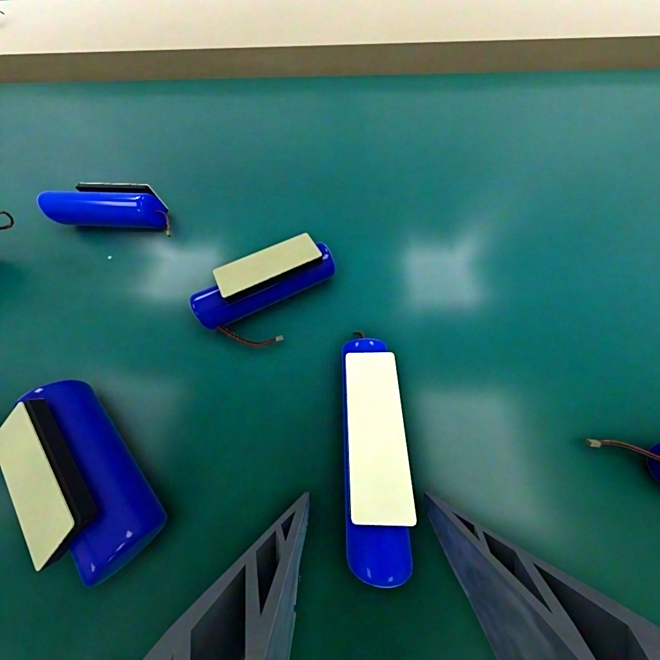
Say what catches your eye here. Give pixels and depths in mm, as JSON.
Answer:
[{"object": "blue battery", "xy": [92, 461], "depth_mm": 61}]

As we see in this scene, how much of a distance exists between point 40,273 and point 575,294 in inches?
11.26

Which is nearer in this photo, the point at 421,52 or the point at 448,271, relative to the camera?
the point at 448,271

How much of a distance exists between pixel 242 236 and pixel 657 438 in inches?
8.02

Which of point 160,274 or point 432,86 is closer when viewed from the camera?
point 160,274

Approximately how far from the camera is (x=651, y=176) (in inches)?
5.35

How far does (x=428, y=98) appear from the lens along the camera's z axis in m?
0.193

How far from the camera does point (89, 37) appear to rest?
239 mm

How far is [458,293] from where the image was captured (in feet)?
0.332

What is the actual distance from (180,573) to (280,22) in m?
0.487

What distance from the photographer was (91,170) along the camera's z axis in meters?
0.156

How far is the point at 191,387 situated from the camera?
8.5cm

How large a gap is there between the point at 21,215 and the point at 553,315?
0.324m

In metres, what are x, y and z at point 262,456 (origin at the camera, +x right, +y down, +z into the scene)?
(-0.025, 0.047, 0.074)

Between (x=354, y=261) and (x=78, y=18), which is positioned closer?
(x=354, y=261)

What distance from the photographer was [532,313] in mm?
95

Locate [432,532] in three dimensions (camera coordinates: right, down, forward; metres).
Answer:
(0.033, 0.065, 0.064)

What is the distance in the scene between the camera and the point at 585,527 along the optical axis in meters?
0.064
